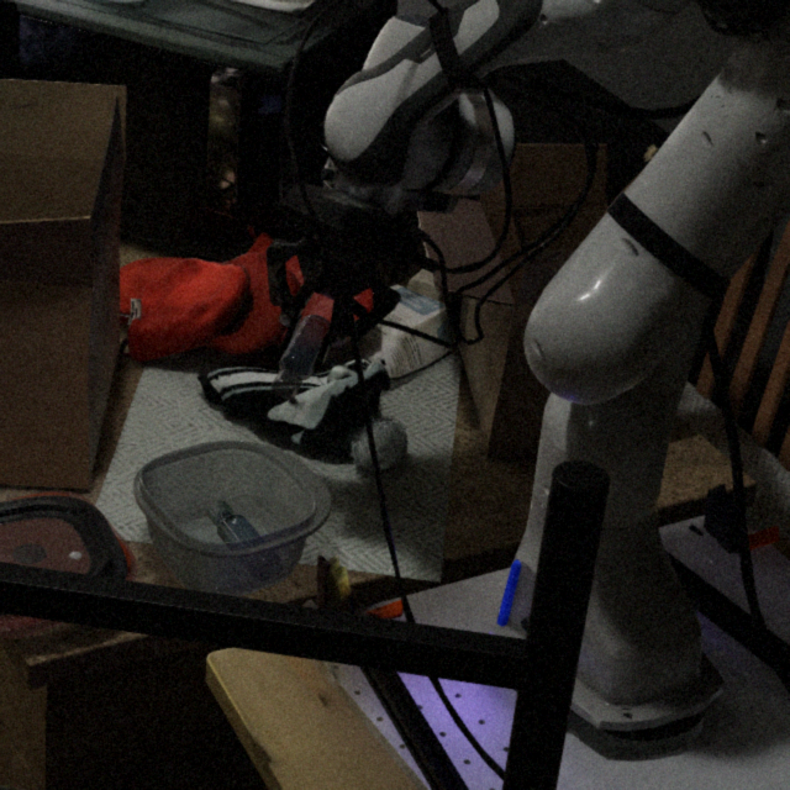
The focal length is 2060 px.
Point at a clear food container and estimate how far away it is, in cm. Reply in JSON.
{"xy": [164, 485], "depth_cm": 206.6}
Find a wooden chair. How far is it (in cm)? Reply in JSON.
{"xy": [780, 258], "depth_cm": 268.1}
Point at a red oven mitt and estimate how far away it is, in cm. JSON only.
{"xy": [164, 324], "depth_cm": 235.0}
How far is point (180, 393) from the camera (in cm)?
232.9
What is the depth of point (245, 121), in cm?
246.6
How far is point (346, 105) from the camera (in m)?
1.76
